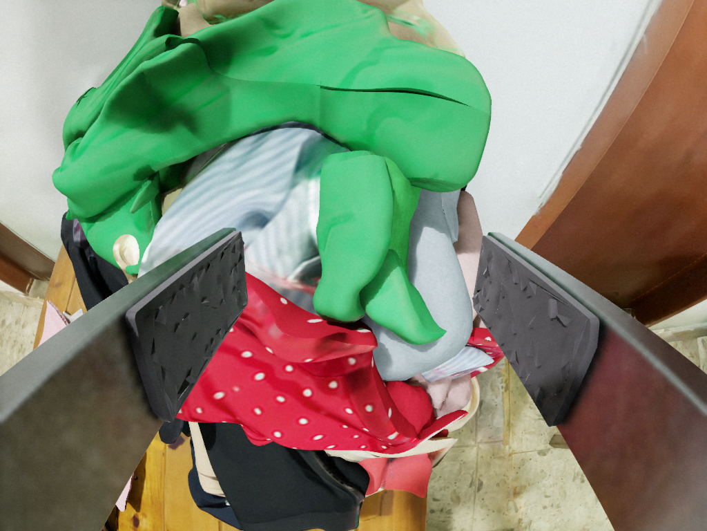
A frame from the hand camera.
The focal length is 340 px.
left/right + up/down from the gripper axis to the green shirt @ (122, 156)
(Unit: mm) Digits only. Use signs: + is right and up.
-133, 40

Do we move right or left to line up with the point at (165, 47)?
left

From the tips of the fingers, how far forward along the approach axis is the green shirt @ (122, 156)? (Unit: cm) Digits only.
7.2

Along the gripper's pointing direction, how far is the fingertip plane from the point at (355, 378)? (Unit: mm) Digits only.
59

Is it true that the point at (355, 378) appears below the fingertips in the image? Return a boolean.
True

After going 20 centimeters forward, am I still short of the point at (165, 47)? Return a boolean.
False

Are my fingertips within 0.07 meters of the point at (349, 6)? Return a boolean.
False

